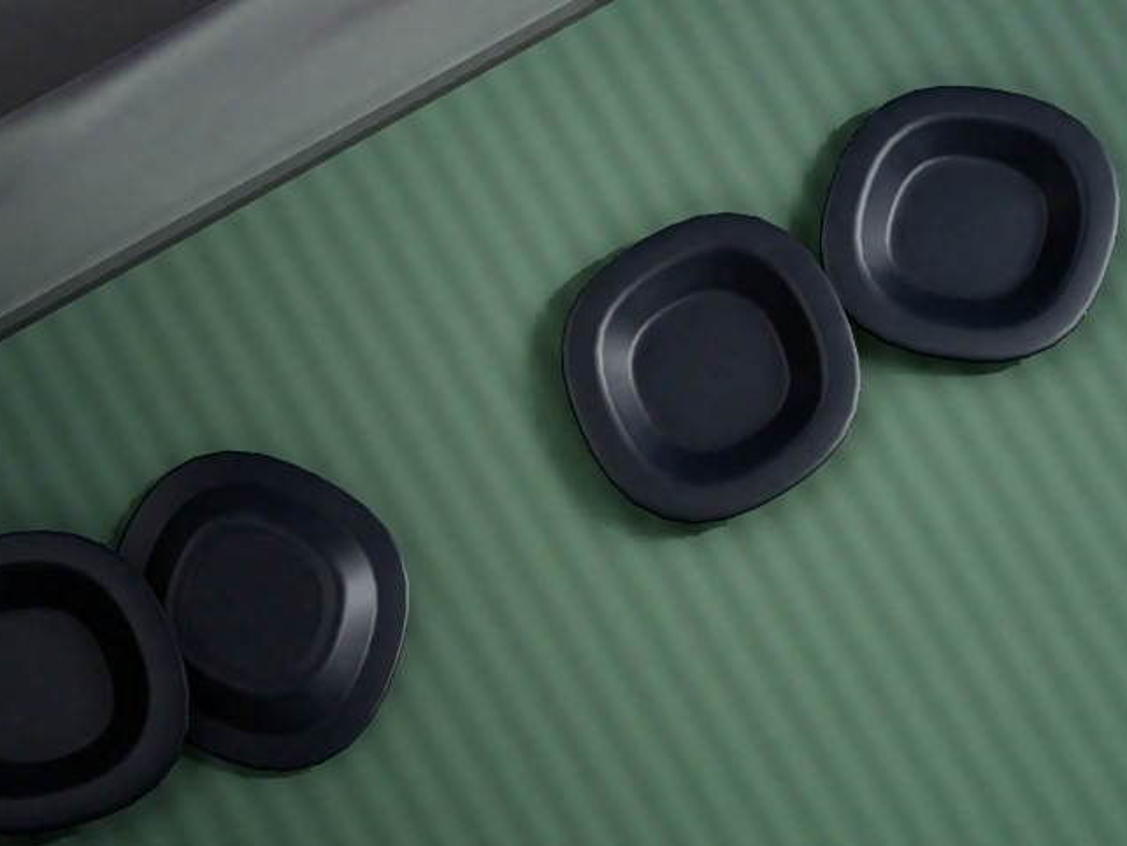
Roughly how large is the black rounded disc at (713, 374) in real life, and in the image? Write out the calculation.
Actual span ≈ 6.3 cm
Opposite edges: (645, 237), (775, 498)
Span in the image = √((775 − 645)² + (498 − 237)²) = 292 px
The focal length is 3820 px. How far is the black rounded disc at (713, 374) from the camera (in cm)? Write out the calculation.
Distance = focal length × actual span / span in the image = 3820 × 6.3 / 292 = 82.4 cm
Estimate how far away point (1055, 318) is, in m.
0.816
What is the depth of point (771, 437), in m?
0.806
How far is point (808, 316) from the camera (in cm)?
81.0
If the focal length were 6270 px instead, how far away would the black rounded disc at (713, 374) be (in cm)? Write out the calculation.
Distance = focal length × actual span / span in the image = 6270 × 6.3 / 292 = 135.3 cm
